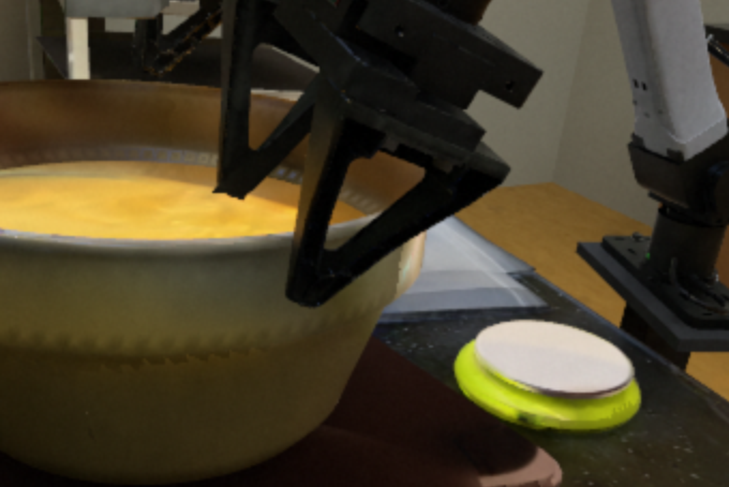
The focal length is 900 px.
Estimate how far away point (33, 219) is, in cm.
48.7
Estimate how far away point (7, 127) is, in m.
0.569
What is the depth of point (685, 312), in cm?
78.9
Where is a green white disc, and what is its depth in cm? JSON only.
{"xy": [534, 370], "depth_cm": 64.9}
